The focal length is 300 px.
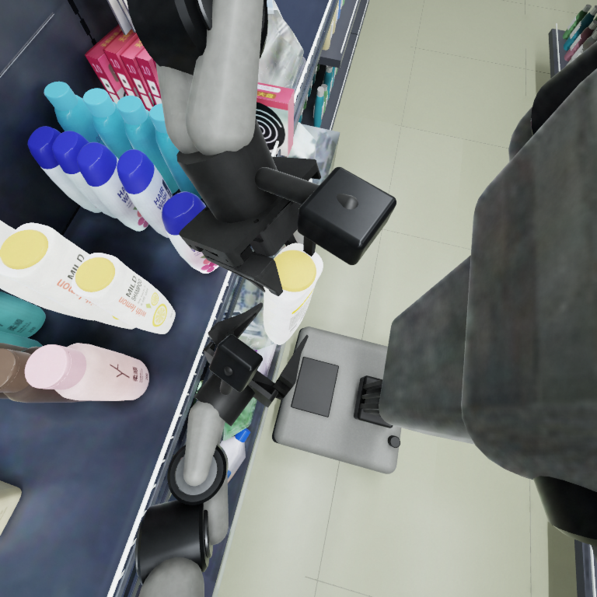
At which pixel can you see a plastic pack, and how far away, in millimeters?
(295,46), 555 millimeters

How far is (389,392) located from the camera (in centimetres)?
40.6

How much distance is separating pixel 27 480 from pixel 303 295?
0.47 meters

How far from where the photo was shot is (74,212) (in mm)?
546

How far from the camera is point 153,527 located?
0.28m

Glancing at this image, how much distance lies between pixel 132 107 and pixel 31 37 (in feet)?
0.53

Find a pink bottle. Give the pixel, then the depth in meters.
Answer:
(107, 369), 0.344 meters

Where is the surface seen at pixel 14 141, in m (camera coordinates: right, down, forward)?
(-0.402, -0.221, 0.423)

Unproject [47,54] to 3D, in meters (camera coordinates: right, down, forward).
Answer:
(-0.367, -0.357, 0.438)

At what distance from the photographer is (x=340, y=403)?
3.791ft

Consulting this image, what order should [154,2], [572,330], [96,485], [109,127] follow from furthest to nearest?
[109,127]
[96,485]
[154,2]
[572,330]

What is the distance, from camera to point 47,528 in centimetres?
38.9

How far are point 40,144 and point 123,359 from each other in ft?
1.05

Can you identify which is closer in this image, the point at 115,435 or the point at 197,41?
the point at 197,41

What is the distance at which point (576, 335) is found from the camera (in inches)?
4.37

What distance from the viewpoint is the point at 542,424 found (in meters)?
0.12

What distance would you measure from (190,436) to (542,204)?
34.1 centimetres

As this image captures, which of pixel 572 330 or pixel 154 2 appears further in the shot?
pixel 154 2

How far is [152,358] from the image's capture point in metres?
0.47
